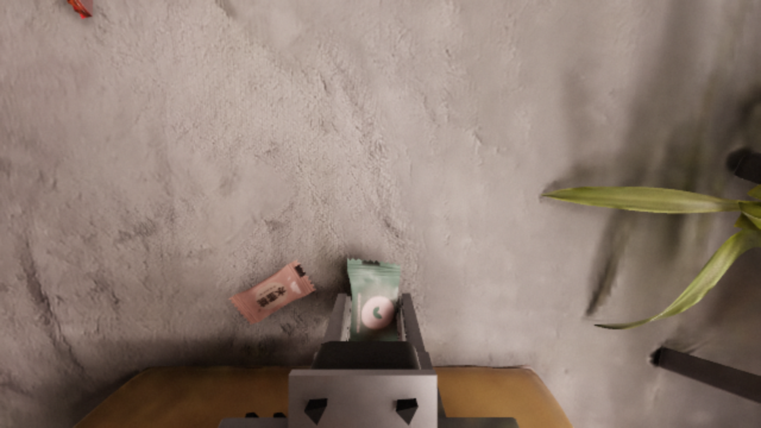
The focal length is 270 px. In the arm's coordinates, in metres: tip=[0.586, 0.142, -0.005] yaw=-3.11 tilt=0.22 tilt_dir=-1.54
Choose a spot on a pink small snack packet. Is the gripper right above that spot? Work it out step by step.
Pink small snack packet: pixel (294, 283)
Going straight down, the gripper lands at: (375, 284)
Error right in the picture ≈ -0.050 m
Error up in the picture ≈ 0.002 m
Picture right, in the arm's axes = (cos(yaw), sin(yaw)) = (cos(-3.11), sin(-3.11)) = (-1.000, -0.032)
Picture up, in the arm's axes = (-sin(yaw), cos(yaw)) = (0.032, -1.000)
Move = error right · picture right + error up · picture up = -0.050 · (-1.000, -0.032) + 0.002 · (0.032, -1.000) = (0.050, 0.000) m
New position = tip + move = (0.586, 0.142) + (0.050, 0.000) = (0.636, 0.142) m
Length of the move = √(0.050² + 0.000²) = 0.050 m
Lined up (within 0.02 m)? 0.050 ≥ 0.02, so no
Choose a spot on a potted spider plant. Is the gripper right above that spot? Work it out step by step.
Potted spider plant: pixel (647, 195)
Going straight down, the gripper lands at: (375, 284)
Error right in the picture ≈ 0.131 m
Error up in the picture ≈ 0.059 m
Picture right, in the arm's axes = (cos(yaw), sin(yaw)) = (cos(-3.11), sin(-3.11)) = (-1.000, -0.032)
Picture up, in the arm's axes = (-sin(yaw), cos(yaw)) = (0.032, -1.000)
Move = error right · picture right + error up · picture up = 0.131 · (-1.000, -0.032) + 0.059 · (0.032, -1.000) = (-0.129, -0.063) m
New position = tip + move = (0.586, 0.142) + (-0.129, -0.063) = (0.457, 0.079) m
Length of the move = √((-0.129)² + (-0.063)²) = 0.144 m
Lined up (within 0.02 m)? 0.144 ≥ 0.02, so no
